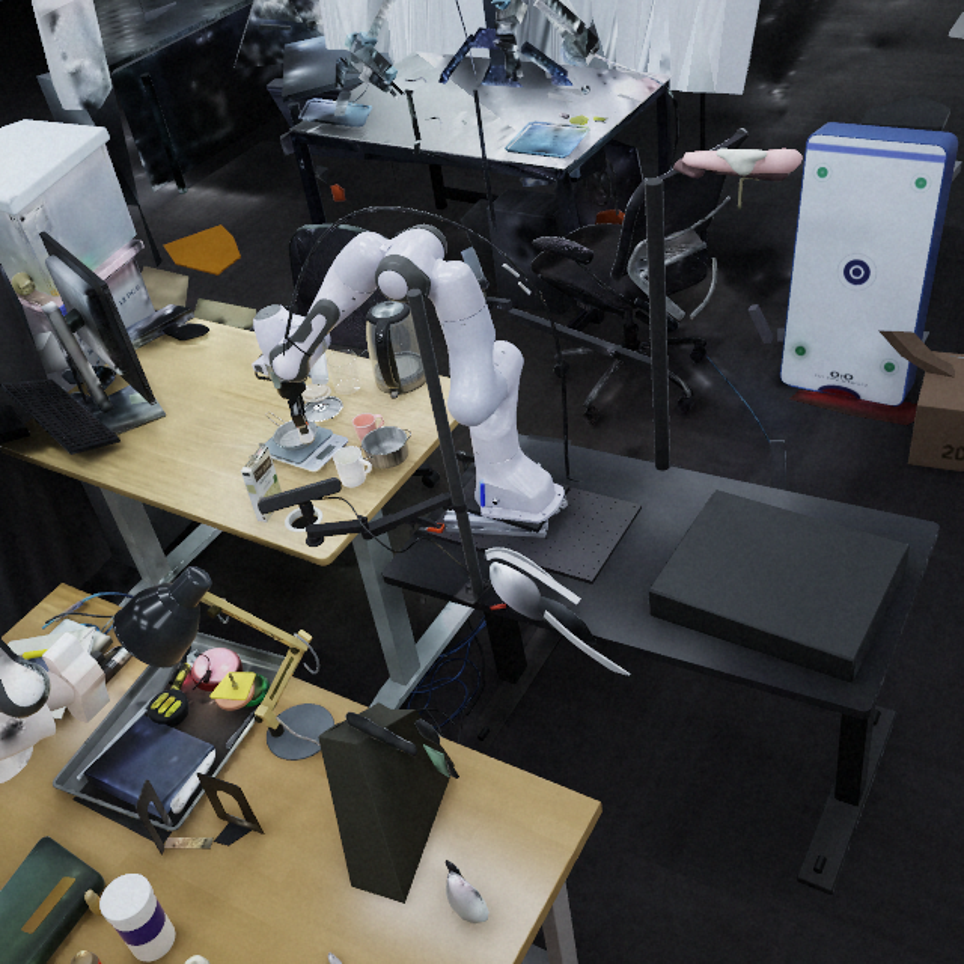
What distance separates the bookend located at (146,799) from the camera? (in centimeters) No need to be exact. 206 cm
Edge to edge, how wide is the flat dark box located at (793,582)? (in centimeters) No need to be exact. 45 cm
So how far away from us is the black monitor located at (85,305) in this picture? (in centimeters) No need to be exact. 290 cm
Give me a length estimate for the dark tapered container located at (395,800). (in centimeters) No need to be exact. 32 cm
